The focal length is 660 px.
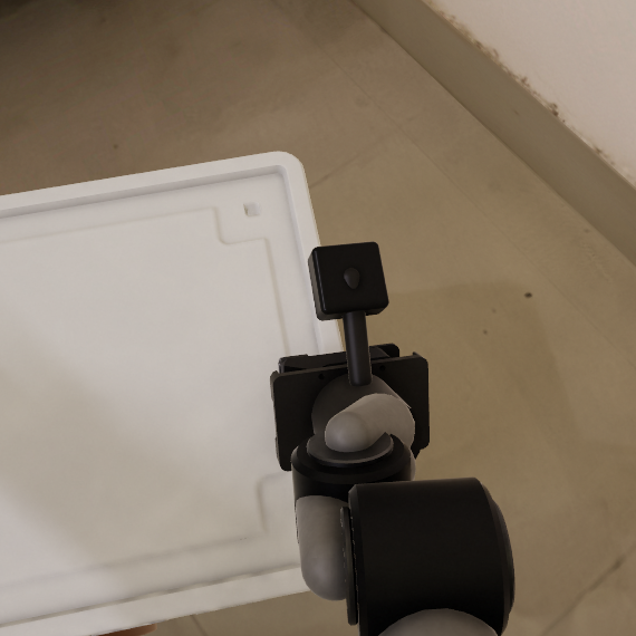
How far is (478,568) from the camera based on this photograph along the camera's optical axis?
9.34 inches

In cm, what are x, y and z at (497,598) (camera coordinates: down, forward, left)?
(10.2, 23.7, -6.5)

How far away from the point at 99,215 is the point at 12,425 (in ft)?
0.63

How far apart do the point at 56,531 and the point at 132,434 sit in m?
0.09

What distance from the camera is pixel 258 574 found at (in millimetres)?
457

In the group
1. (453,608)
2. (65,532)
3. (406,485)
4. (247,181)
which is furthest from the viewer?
(247,181)

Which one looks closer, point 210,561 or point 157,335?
point 210,561

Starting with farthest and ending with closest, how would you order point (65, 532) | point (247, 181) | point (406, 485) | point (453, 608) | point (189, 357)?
point (247, 181), point (189, 357), point (65, 532), point (406, 485), point (453, 608)

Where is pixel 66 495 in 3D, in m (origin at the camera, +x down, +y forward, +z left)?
(0.131, 0.482, 0.186)

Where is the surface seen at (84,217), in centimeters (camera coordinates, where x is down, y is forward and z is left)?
(-8.9, 57.8, 20.6)

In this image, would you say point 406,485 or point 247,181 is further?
point 247,181

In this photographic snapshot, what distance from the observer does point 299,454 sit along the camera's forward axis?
313 millimetres

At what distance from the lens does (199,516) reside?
0.47 metres

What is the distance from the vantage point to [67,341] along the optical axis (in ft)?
1.74

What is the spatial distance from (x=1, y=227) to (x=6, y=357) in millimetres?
125

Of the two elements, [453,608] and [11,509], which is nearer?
[453,608]

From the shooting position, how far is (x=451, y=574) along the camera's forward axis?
0.24 meters

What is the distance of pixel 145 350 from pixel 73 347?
0.06 m

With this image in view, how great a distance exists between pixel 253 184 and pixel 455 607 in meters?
0.43

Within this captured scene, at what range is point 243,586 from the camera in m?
0.45

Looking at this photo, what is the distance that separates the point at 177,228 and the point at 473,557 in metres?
0.41

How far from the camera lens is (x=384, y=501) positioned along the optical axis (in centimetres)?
25.5

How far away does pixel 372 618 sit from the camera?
238 mm
